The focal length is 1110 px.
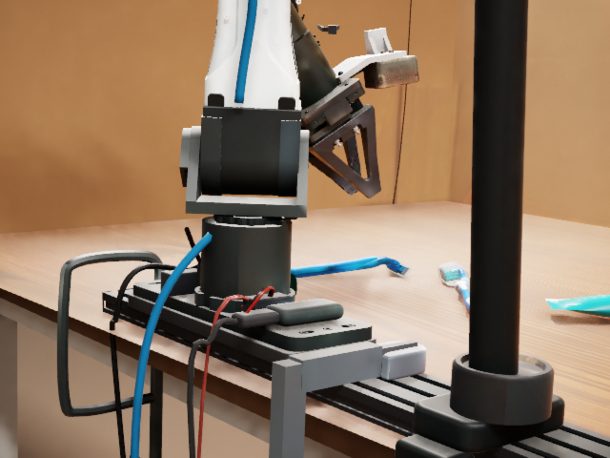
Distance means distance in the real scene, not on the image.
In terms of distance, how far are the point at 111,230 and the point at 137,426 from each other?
1.798 ft

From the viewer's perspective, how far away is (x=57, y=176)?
1.26m

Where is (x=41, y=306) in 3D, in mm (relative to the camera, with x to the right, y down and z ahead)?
(-228, 67, 963)

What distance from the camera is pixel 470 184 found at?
1629 millimetres

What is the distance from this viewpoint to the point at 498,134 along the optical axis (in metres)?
0.52

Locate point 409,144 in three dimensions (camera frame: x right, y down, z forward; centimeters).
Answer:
(15.1, -12.2, 161.1)

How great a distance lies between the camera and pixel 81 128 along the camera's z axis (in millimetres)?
1276

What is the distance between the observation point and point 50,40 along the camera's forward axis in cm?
123.6

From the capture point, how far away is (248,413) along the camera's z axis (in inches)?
32.04

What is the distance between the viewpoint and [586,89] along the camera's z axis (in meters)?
1.46

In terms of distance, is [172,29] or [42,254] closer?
[42,254]

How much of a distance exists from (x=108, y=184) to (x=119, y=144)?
0.05m

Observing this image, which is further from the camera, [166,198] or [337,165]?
[166,198]

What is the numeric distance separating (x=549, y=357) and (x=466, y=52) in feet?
2.95

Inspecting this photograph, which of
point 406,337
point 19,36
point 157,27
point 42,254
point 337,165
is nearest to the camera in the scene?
point 406,337

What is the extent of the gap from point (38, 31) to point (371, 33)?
15.80 inches

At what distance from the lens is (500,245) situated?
53.3cm
